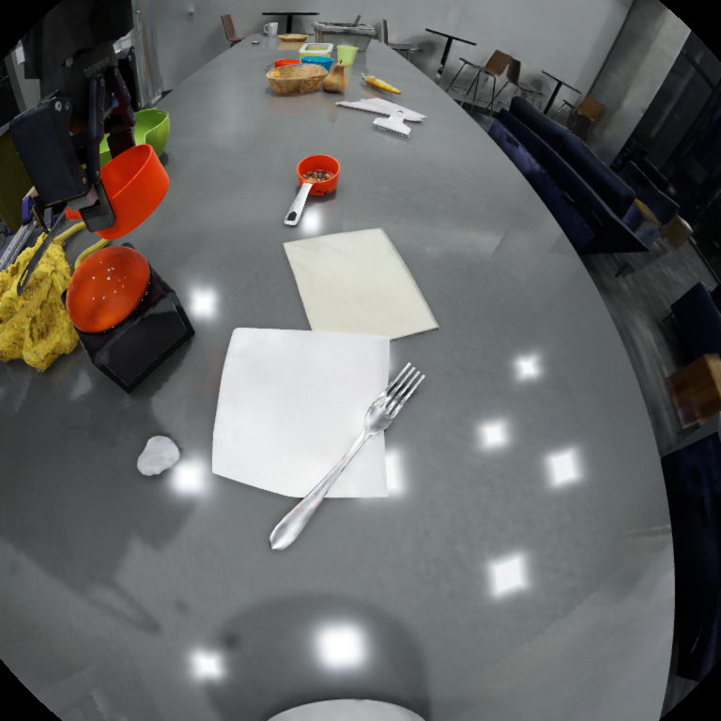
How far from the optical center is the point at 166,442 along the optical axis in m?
0.242

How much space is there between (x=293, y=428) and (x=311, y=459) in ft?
0.103

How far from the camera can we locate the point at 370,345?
32.5 centimetres

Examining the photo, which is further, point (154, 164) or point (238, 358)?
point (238, 358)

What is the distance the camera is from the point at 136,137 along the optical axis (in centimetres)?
42.6

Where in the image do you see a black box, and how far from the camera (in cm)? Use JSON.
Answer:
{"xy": [124, 339], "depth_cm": 21.3}

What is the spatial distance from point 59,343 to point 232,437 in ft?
0.794

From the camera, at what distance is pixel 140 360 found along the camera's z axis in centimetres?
24.5

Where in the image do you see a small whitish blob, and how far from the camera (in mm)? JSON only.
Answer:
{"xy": [167, 454], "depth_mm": 236}

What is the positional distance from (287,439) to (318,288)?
0.552 feet

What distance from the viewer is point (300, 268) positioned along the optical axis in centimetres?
35.7

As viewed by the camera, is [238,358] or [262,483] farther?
[238,358]

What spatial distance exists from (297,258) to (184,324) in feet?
0.506

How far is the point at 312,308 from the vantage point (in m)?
0.334

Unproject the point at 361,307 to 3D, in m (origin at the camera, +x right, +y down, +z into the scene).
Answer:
(0.002, -0.057, 0.345)

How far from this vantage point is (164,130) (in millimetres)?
375

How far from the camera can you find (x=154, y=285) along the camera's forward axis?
0.232 metres

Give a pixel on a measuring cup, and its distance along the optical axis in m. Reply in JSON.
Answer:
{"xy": [131, 183], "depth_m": 0.149}

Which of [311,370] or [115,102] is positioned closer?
[115,102]

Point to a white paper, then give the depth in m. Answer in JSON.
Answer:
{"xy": [275, 436], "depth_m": 0.269}

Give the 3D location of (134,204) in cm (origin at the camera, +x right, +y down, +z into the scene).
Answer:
(-15.1, -10.5, 16.1)
